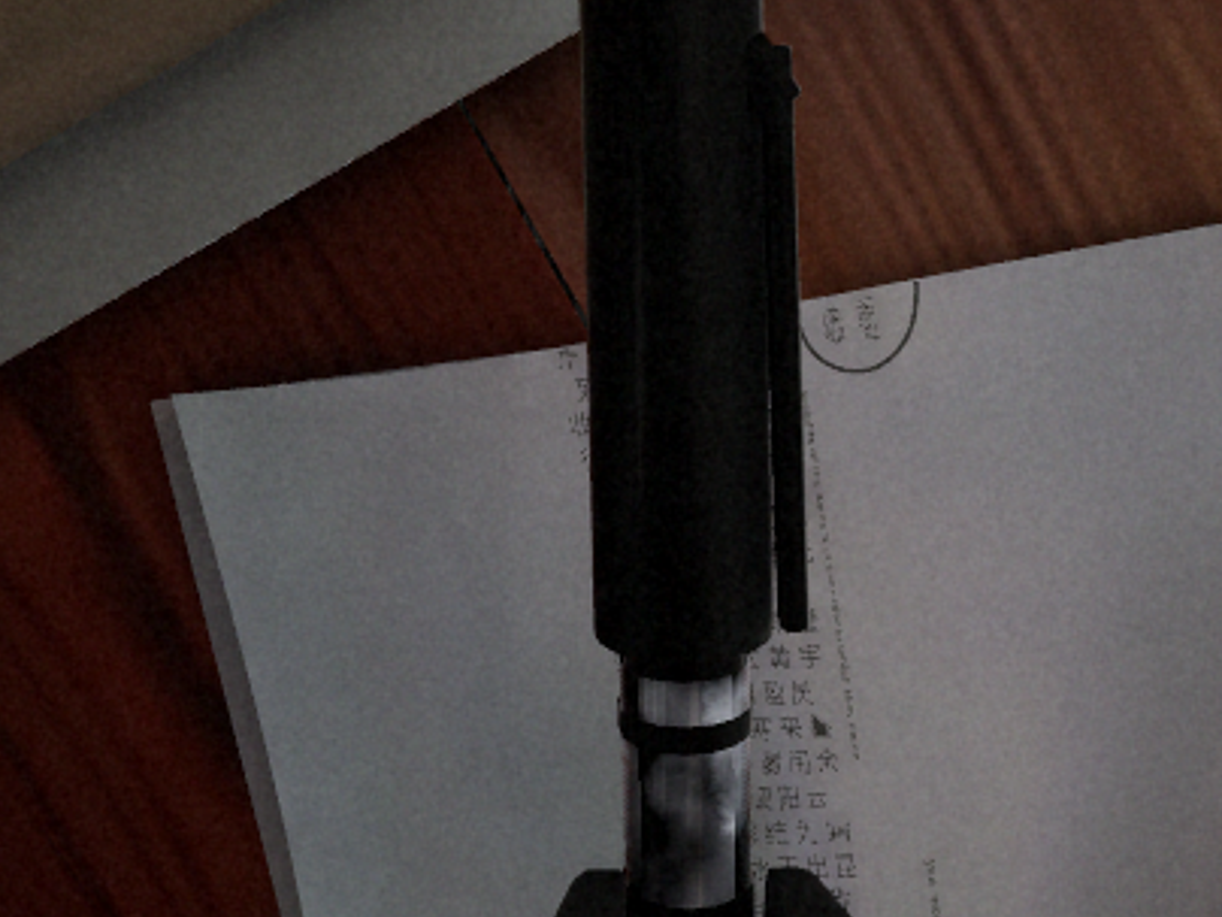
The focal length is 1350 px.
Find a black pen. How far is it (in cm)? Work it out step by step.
Pixel: (697, 52)
Edge pixels: (592, 627), (809, 622)
Size in the image = sqrt((809 - 592)^2 + (627 - 622)^2) = 217 px
True size ≈ 1.4 cm
Depth = focal length * true size / size in the image = 1350 * 1.4 / 217 = 8.7 cm
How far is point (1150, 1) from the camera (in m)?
0.238
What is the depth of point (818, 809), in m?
0.263
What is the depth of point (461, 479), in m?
0.253
